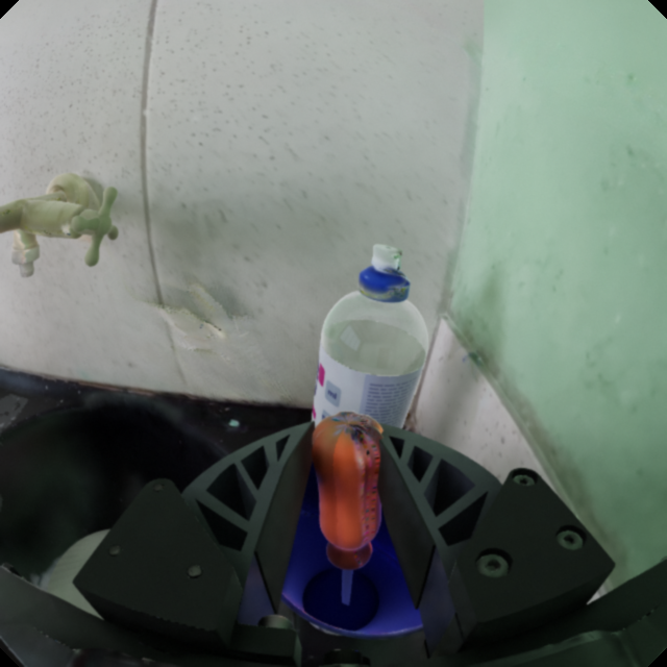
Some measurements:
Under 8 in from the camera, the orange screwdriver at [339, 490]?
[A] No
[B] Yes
B
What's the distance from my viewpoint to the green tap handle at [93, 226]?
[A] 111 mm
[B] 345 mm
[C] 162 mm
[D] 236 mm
C
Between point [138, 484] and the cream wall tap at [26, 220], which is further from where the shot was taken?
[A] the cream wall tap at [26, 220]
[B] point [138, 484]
B
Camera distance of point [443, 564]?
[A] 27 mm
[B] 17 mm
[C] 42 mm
C
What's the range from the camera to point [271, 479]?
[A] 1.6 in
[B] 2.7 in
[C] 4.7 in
B
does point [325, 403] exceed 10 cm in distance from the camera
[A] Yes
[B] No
A
